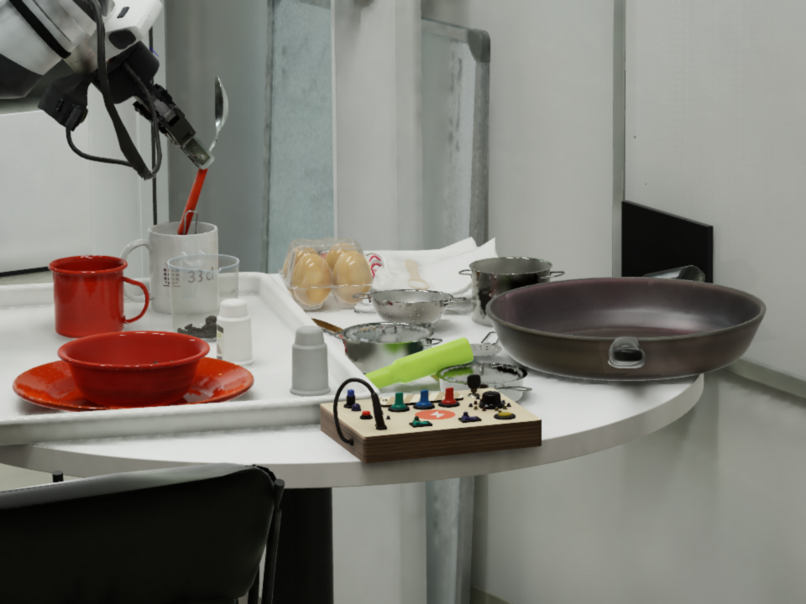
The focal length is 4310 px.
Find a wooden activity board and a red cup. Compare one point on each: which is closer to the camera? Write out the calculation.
Wooden activity board: pixel (412, 429), depth ≈ 440.3 cm
Red cup: pixel (82, 294), depth ≈ 489.4 cm
Comparison: 440.3 < 489.4
Closer to the camera: wooden activity board
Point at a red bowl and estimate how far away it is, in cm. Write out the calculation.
Location: (97, 357)
Opposite edges: (69, 369), (197, 369)
Span in pixels = 197 - 69 = 128 px
Physical span ≈ 13.6 cm
Depth = focal length × physical span / span in pixels = 4310 × 13.6 / 128 = 457.9 cm
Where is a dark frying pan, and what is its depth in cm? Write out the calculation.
Location: (660, 335)
Opposite edges: (494, 328), (758, 328)
Span in pixels = 758 - 494 = 264 px
Physical span ≈ 29.0 cm
Depth = focal length × physical span / span in pixels = 4310 × 29.0 / 264 = 473.4 cm
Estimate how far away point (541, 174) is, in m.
5.917
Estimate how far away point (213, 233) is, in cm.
502.8
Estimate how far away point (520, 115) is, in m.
5.947
